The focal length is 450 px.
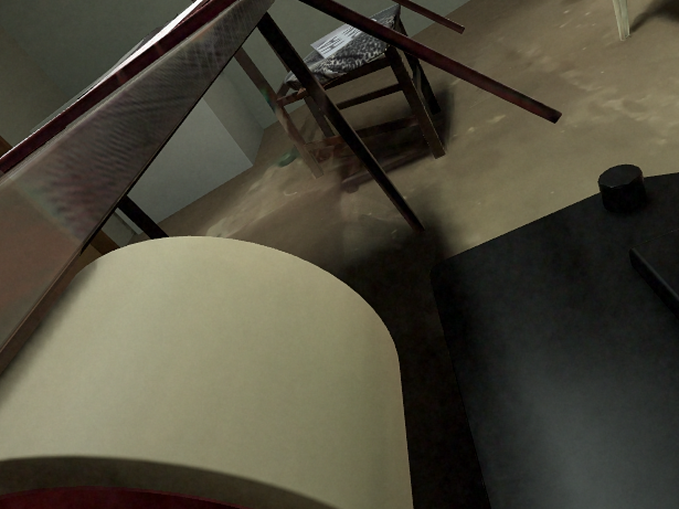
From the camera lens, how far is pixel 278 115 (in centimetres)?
196.1

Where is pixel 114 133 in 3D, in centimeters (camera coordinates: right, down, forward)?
(-6.2, -3.3, 12.5)

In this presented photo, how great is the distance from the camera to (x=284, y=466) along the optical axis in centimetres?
6.0

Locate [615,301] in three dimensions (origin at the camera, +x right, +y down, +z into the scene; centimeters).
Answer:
(33.7, 5.9, 54.5)

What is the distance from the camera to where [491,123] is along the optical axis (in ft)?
5.38

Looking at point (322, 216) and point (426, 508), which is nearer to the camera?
point (426, 508)

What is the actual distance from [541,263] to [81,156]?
650 millimetres

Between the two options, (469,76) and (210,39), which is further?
(469,76)

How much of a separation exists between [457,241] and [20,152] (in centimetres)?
101.3

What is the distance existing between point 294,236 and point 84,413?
1.76 meters

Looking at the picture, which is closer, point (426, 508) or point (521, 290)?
point (521, 290)

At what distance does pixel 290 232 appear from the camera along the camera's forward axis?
6.105 feet

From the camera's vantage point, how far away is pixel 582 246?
2.083 ft

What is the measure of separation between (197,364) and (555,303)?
0.61 metres

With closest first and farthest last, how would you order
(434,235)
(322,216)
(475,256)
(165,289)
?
1. (165,289)
2. (475,256)
3. (434,235)
4. (322,216)

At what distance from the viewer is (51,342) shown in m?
0.07

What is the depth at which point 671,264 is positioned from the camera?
50.9cm

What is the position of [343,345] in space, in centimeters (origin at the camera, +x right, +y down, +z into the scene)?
(0.1, 1.8, 8.6)

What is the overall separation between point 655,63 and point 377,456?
67.70 inches

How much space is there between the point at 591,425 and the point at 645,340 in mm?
119

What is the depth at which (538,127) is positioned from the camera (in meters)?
1.46

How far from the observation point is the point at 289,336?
7.9 cm

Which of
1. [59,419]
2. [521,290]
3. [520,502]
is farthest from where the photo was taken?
[521,290]
